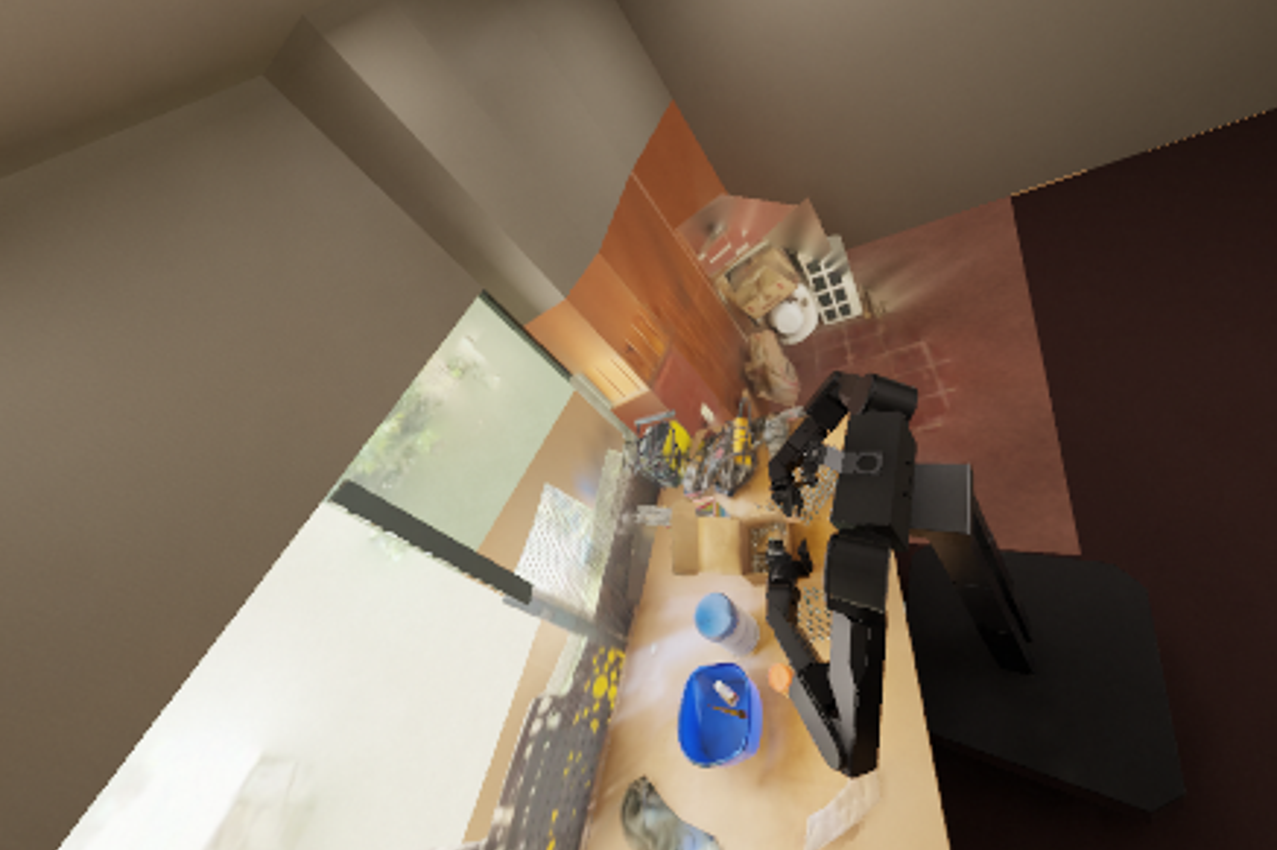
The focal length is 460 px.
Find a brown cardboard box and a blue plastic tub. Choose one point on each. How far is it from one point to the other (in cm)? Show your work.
Brown cardboard box: pixel (691, 550), depth ≈ 152.6 cm
Blue plastic tub: pixel (705, 734), depth ≈ 129.6 cm
Difference in the image plane ≈ 44.0 cm
Depth difference = 152.6 − 129.6 = 23.0 cm
Distance = √(difference in the image plane² + depth difference²) = √(44.0² + 23.0²) = 49.6 cm
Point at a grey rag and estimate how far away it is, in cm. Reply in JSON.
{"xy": [656, 848], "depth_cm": 118.3}
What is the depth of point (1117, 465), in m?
1.728
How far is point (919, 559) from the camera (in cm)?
169.8
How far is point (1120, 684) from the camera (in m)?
1.222
